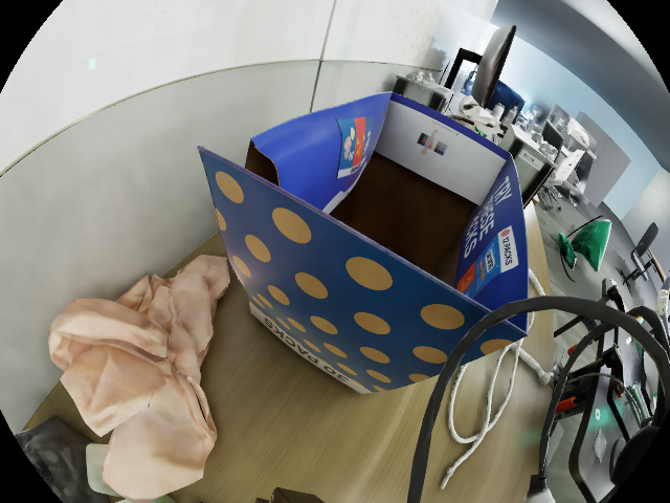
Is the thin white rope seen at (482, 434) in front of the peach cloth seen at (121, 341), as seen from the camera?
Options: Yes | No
No
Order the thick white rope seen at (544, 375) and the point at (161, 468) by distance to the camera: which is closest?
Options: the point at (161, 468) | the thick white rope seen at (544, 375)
the point at (161, 468)
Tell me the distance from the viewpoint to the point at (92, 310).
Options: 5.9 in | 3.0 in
5.9 in
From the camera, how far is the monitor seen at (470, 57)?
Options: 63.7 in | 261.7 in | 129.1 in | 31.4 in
31.4 in
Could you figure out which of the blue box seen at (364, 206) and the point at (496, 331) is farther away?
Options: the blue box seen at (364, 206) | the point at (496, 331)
the blue box seen at (364, 206)
